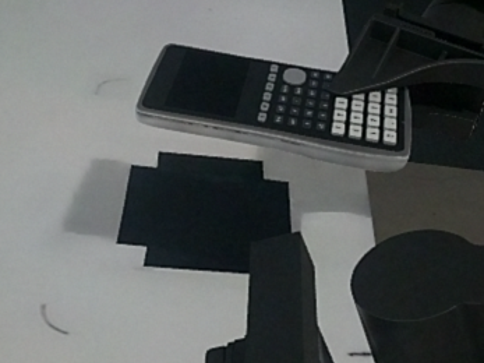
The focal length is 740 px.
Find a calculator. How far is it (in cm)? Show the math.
Position in the image: (318, 124)
Edge pixels: (146, 79), (411, 133)
Size in pixels = sqrt((411 - 146)^2 + (133 - 79)^2) = 270 px
True size: about 18.6 cm
Distance from the camera = focal length * true size / size in pixels = 740 * 18.6 / 270 = 51.0 cm
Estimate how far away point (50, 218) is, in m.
0.642
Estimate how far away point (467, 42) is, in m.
0.567
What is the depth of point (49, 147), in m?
0.710
